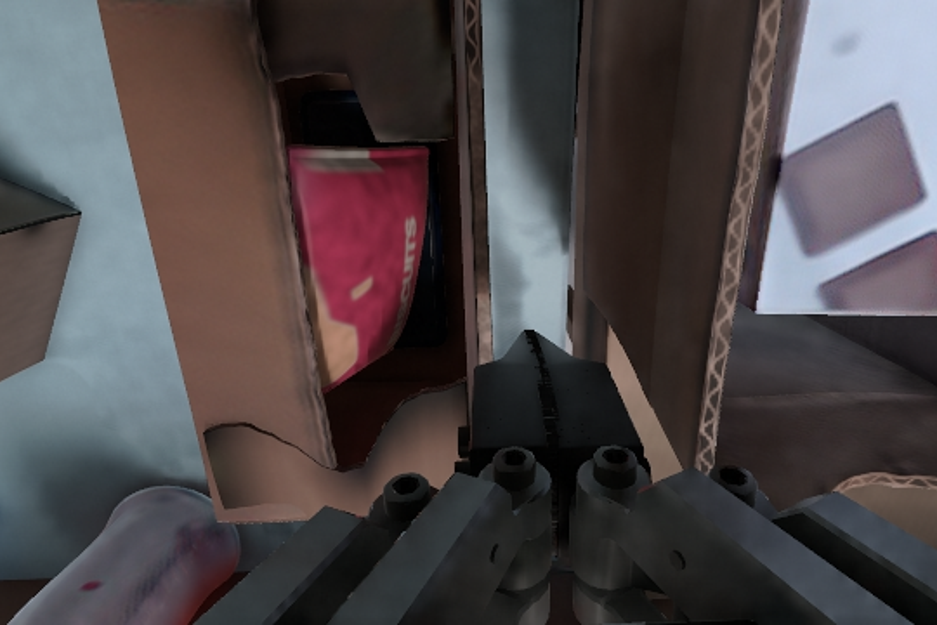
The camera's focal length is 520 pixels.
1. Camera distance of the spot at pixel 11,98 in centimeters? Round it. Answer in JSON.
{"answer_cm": 31}
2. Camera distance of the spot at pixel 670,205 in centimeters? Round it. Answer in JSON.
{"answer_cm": 15}
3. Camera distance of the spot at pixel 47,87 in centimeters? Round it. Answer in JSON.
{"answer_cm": 31}
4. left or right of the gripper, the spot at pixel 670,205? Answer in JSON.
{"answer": "right"}
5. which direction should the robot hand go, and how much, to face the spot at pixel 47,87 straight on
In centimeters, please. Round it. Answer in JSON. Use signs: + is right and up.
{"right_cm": -27, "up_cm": 7}
